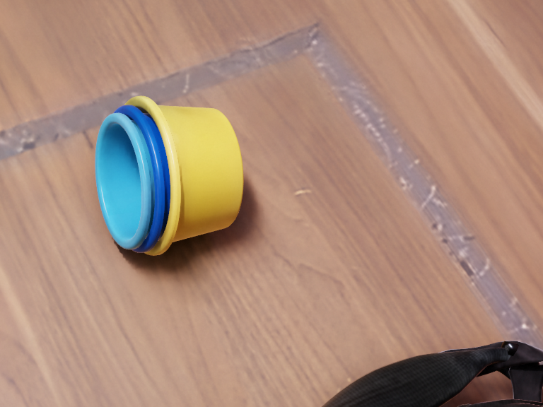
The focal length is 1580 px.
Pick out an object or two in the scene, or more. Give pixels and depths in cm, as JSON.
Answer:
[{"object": "yellow round container", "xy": [202, 181], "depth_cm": 84.1}]

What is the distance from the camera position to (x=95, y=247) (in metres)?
0.888

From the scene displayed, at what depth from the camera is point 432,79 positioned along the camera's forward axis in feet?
3.211

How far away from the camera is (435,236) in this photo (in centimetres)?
91.4

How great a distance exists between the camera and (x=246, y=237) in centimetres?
90.1

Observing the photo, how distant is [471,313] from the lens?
2.913 feet

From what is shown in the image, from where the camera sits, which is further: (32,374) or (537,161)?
(537,161)

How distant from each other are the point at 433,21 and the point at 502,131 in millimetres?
92

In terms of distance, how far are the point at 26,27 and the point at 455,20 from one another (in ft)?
0.887

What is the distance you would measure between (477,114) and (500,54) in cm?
5.2

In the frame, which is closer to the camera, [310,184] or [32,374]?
[32,374]

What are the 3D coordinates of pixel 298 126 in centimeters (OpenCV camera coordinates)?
(1.6, -4.6, 94.8)

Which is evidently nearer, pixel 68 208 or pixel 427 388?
pixel 427 388

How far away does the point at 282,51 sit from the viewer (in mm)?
979

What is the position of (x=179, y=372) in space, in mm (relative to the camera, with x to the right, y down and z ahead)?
(-49, 91, 850)

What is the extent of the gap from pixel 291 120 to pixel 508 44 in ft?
0.507

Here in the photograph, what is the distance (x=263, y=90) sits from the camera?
3.154 ft

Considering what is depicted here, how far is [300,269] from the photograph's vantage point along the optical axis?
0.893 metres
